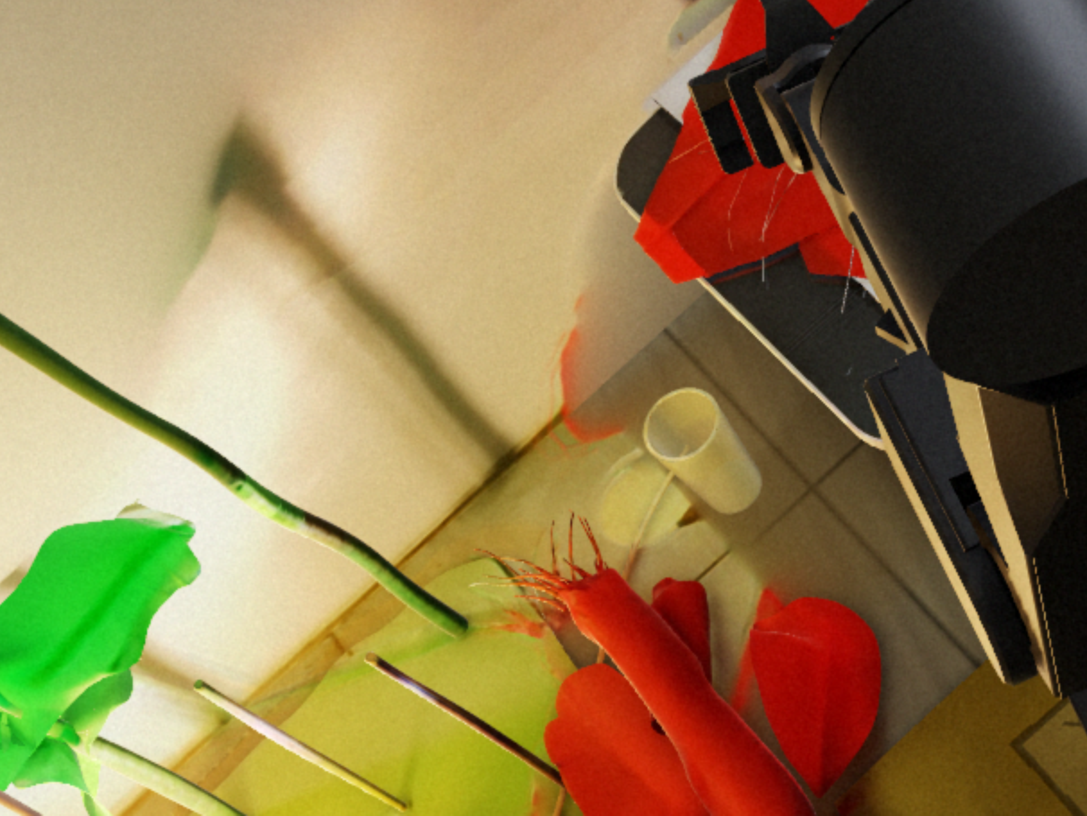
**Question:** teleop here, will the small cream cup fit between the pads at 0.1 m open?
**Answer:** yes

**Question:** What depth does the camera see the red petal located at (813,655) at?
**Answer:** 1.48 m

